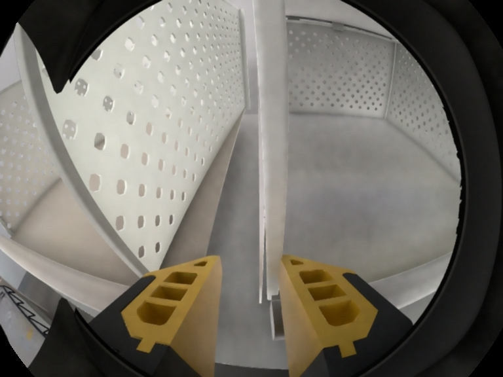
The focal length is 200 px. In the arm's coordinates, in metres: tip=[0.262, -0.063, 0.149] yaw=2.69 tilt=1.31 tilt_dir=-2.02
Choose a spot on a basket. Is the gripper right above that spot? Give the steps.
Basket: at (373, 223)
Spot straight below the gripper: (254, 303)
Gap right in the image ≈ 0.111 m
Gap up in the image ≈ 0.047 m
Image right, in the arm's axes = (cos(yaw), sin(yaw)) = (cos(2.69), sin(2.69)) = (-0.900, 0.436)
Image up, in the arm's axes = (-sin(yaw), cos(yaw)) = (-0.436, -0.900)
Move = gap right × image right + gap up × image up = 0.111 × (-0.900, 0.436) + 0.047 × (-0.436, -0.900) = (-0.120, 0.006) m
Goal = tip + move = (0.262, -0.063) + (-0.120, 0.006) = (0.142, -0.057) m
Length of the move = √((-0.120)² + 0.006²) = 0.120 m
Lined up (within 0.02 m)? 0.120 ≥ 0.02, so no
